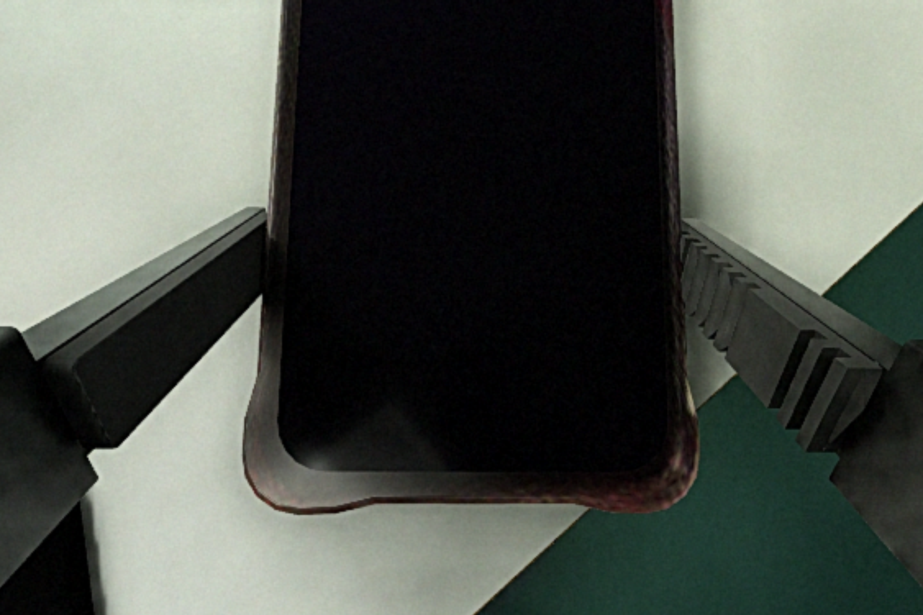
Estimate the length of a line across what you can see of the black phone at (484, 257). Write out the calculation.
Physical span: about 7.7 cm
Endpoints: (263, 257), (679, 257)
Apparent span = 679 - 263 = 416 px
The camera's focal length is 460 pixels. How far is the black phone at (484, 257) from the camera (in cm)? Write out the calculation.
Distance = focal length * physical span / apparent span = 460 * 7.7 / 416 = 8.5 cm
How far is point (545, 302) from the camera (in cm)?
8.5
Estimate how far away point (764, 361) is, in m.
0.06
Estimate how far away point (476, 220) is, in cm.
8.6
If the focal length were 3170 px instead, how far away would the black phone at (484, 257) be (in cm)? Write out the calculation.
Distance = focal length * physical span / apparent span = 3170 * 7.7 / 416 = 58.7 cm
